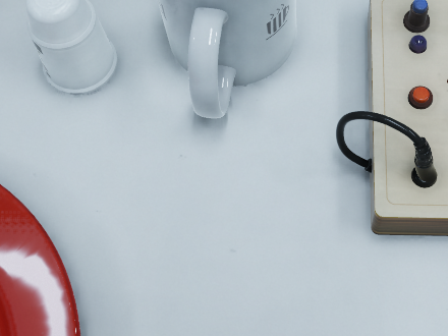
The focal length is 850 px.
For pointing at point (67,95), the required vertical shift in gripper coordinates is down.
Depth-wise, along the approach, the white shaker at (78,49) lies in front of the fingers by 372 mm.
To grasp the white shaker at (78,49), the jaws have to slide left.
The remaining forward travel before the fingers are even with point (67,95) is 395 mm.
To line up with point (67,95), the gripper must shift left.
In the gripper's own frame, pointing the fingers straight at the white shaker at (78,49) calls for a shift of 122 mm left and 91 mm down.
